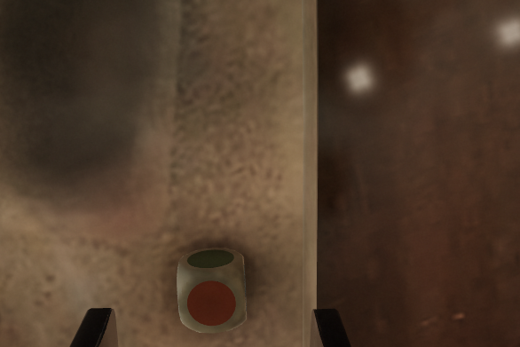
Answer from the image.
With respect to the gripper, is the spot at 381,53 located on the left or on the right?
right
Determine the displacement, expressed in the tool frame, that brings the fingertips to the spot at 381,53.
2.0 inches to the right / 2.8 inches up / 2.1 inches forward
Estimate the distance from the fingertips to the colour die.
0.9 inches
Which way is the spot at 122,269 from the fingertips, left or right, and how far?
1.3 inches to the left
